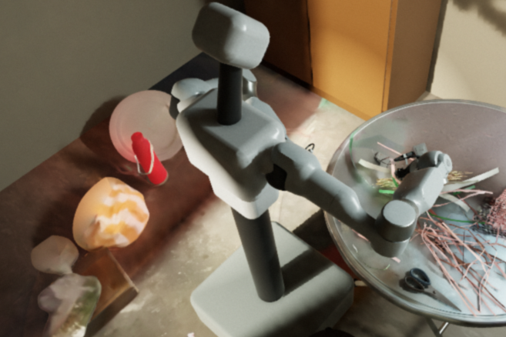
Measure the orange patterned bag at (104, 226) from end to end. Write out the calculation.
Physical size: about 45.4 cm
Opposite edges: (89, 251), (130, 186)
Size in the image = sqrt((130 - 89)^2 + (251 - 186)^2) = 77 px
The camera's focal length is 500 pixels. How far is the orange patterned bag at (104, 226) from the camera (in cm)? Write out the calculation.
Depth = focal length * physical size / size in the image = 500 * 45.4 / 77 = 294.8 cm
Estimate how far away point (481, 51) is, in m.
2.905
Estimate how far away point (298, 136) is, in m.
3.252
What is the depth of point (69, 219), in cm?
299.0
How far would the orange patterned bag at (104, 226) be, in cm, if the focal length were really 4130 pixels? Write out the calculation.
Depth = focal length * physical size / size in the image = 4130 * 45.4 / 77 = 2435.1 cm
